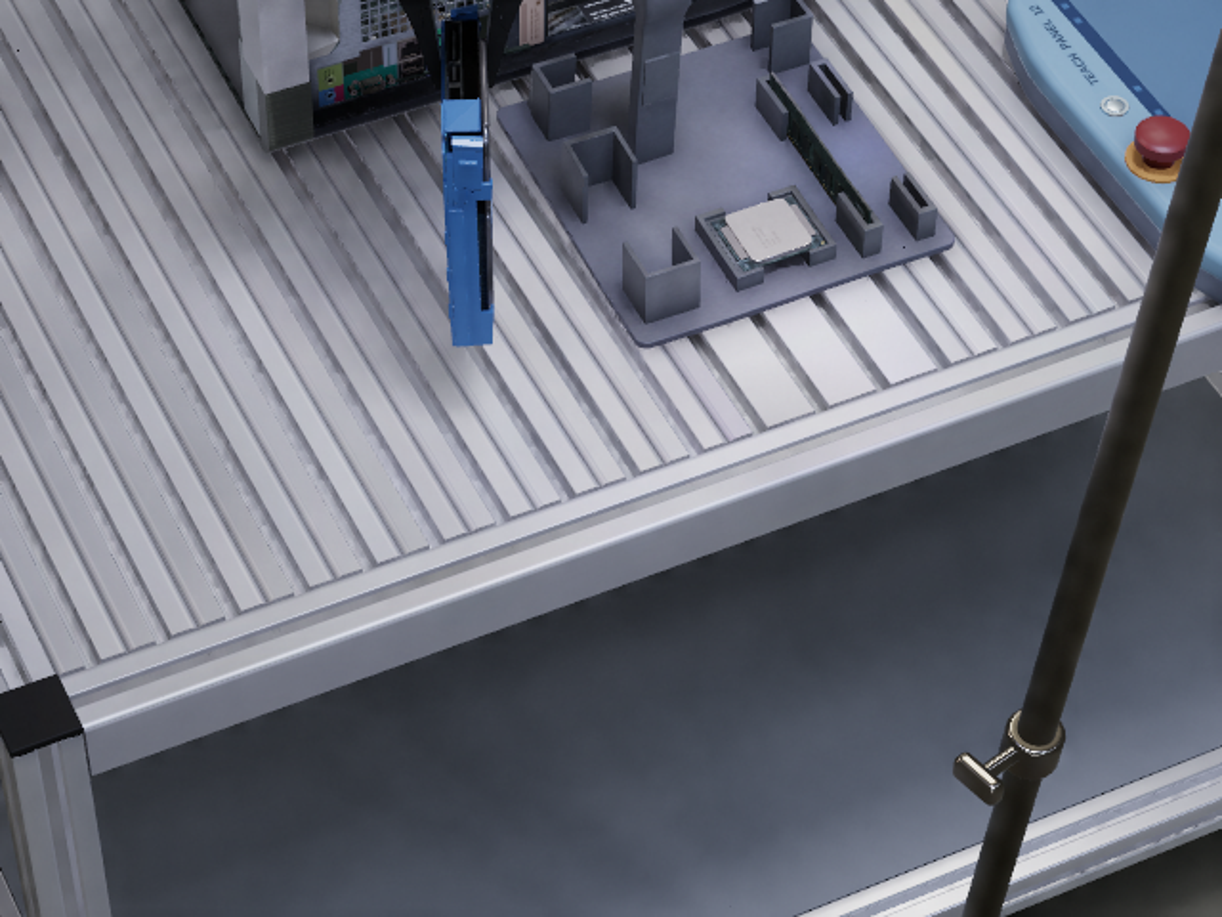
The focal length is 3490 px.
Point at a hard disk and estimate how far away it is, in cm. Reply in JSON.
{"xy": [466, 308], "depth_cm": 190.6}
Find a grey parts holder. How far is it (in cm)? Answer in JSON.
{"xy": [610, 155], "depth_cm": 208.9}
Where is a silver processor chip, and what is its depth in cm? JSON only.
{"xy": [741, 230], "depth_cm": 205.7}
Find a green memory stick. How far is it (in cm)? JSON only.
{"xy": [804, 134], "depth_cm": 210.3}
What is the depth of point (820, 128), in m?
2.14
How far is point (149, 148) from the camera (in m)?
2.12
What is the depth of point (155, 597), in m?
1.89
